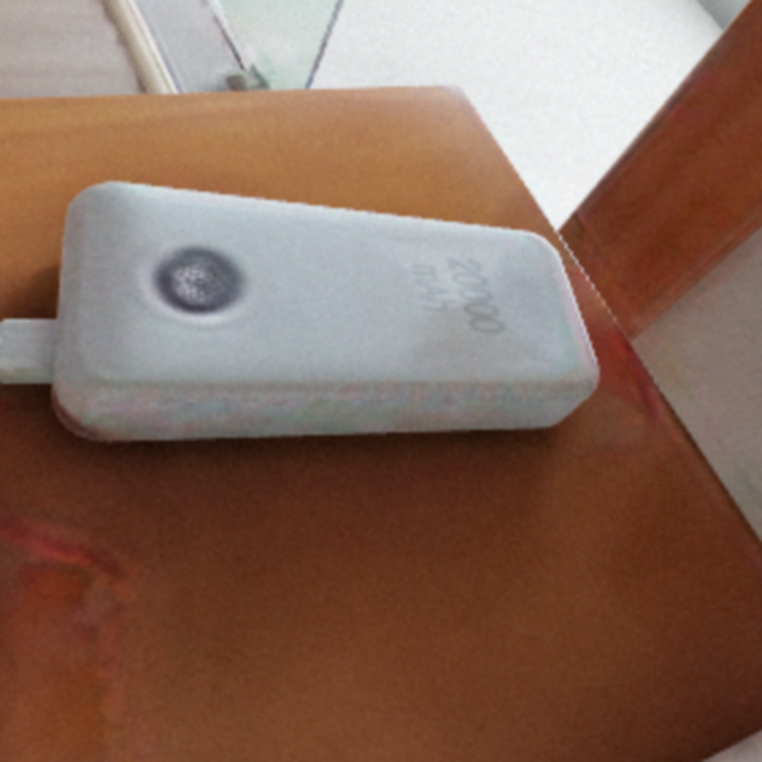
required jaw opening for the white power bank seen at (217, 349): 2.7 inches.
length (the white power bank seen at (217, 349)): 6.0 inches.
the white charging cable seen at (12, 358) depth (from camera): 7.0 inches.
